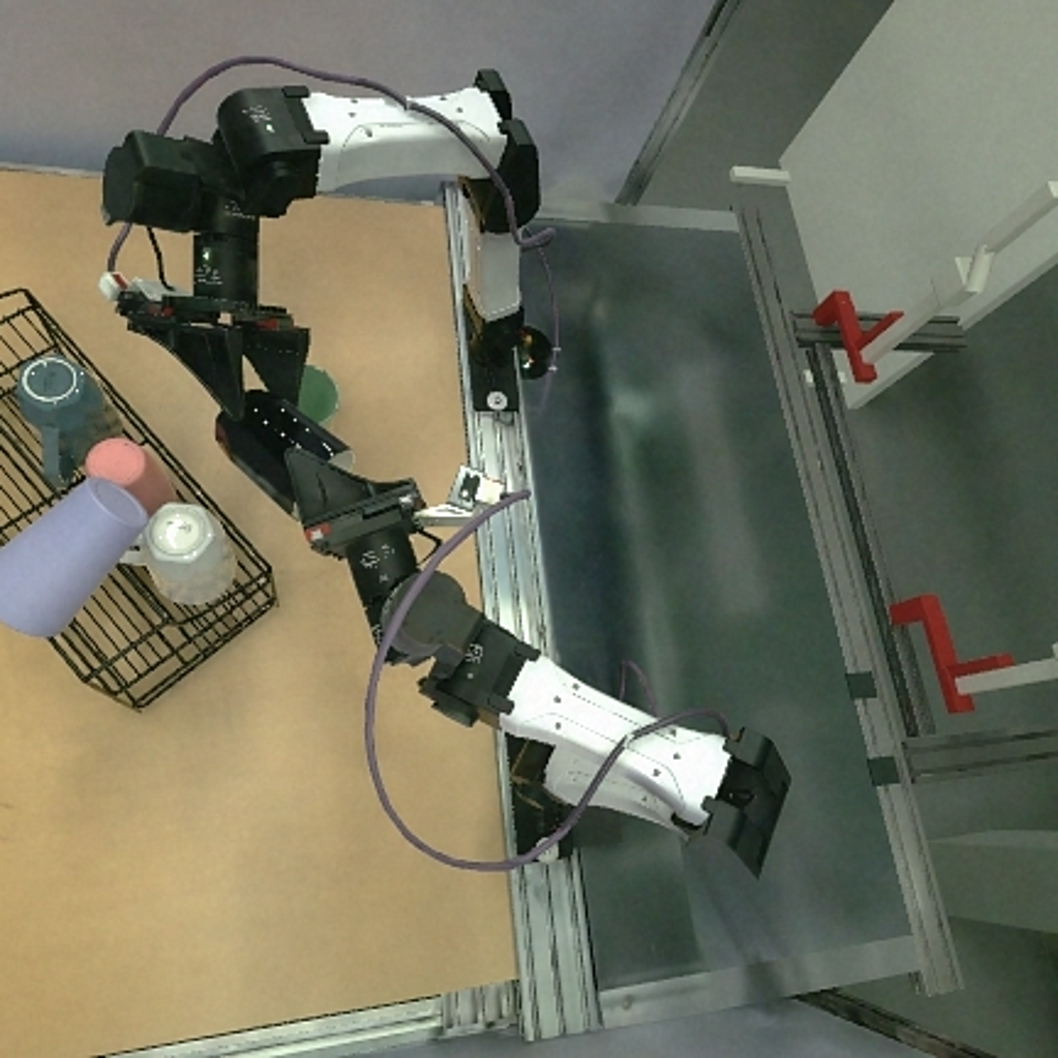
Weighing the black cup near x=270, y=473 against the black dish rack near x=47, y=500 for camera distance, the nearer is the black cup.
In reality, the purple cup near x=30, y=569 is 7.5 cm wide.
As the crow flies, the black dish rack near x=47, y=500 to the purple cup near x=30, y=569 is 20.9 cm.
